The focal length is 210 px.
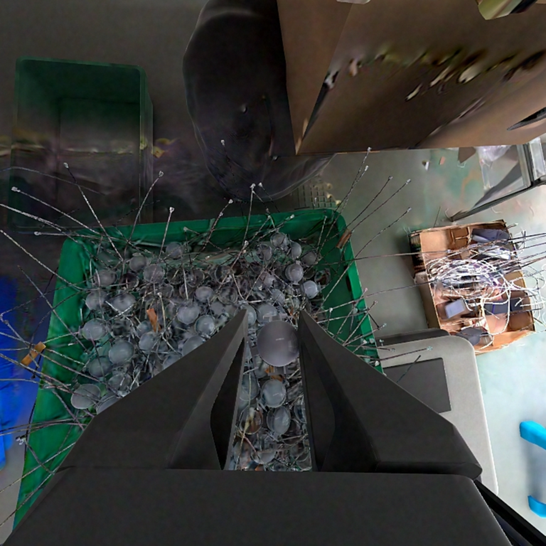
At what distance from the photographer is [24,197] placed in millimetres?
611

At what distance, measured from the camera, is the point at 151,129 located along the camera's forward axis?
0.738 meters

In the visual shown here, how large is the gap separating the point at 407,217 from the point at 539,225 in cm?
65.4

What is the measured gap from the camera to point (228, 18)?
0.359 meters

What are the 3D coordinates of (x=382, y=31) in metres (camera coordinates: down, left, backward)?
(-0.233, -0.105, -0.201)

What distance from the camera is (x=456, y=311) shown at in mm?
819

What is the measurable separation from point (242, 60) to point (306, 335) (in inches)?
19.52

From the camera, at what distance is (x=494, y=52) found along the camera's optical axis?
0.237m

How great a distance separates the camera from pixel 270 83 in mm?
376

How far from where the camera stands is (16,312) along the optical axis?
0.664 metres

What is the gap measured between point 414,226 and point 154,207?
101.6 cm

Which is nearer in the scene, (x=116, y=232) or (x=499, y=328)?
(x=116, y=232)

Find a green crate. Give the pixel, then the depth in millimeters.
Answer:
[121,340], 239 millimeters

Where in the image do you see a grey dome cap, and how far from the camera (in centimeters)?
(274, 345), 10.4 centimeters

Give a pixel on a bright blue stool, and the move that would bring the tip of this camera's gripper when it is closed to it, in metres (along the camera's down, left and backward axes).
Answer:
[531, 427], offset (0.585, -1.019, -0.707)

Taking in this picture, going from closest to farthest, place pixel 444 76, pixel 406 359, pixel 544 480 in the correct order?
pixel 444 76 < pixel 406 359 < pixel 544 480

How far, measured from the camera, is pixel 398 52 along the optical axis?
22.3 centimetres

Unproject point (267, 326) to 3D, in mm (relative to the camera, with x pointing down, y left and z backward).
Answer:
(29, 3, -112)

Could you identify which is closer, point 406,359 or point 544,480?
point 406,359

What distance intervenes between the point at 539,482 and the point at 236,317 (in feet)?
5.121
